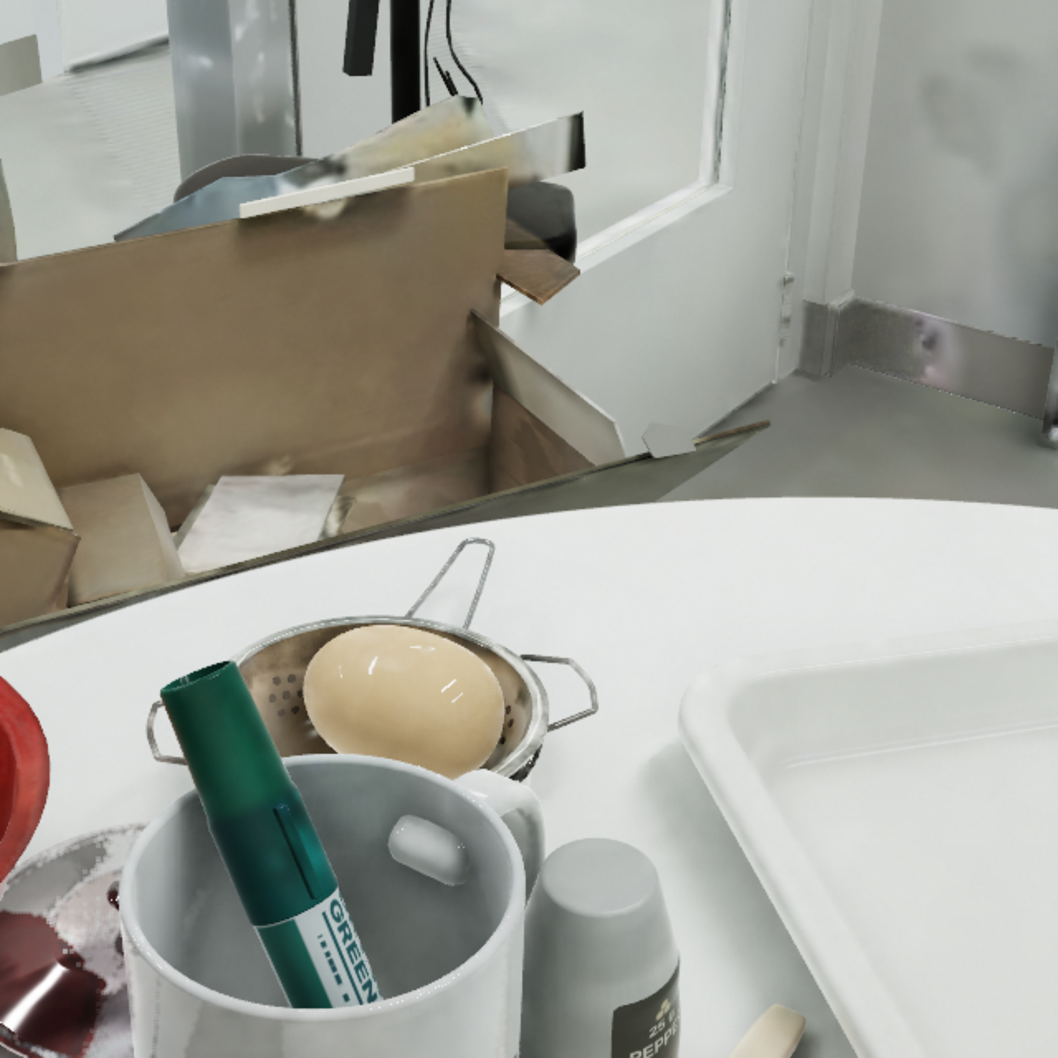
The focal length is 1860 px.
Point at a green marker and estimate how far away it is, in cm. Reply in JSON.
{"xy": [326, 979], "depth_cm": 39.3}
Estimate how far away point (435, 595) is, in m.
0.65
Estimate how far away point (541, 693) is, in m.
0.54
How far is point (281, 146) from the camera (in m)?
1.49
